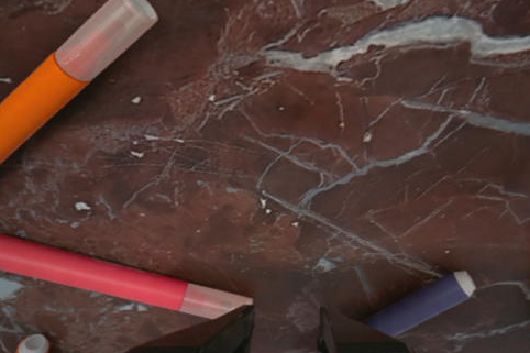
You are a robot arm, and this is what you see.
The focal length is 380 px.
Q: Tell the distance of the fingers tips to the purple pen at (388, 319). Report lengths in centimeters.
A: 6.9 centimeters, roughly.
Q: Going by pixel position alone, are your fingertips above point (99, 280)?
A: No.
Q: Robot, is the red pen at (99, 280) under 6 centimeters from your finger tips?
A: No
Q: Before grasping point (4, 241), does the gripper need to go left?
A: Yes
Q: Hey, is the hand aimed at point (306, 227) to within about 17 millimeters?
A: No
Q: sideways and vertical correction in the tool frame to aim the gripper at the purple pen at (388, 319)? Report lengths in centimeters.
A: It's 5.2 centimeters to the right and 2.4 centimeters down.
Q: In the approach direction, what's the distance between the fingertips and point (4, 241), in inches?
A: Around 0.5 inches to go.
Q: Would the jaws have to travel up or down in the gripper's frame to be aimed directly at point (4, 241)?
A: In gripper coordinates, the vertical direction toward point (4, 241) is up.
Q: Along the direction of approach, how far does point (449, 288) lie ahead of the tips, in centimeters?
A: 3.0 centimeters in the pointing direction.
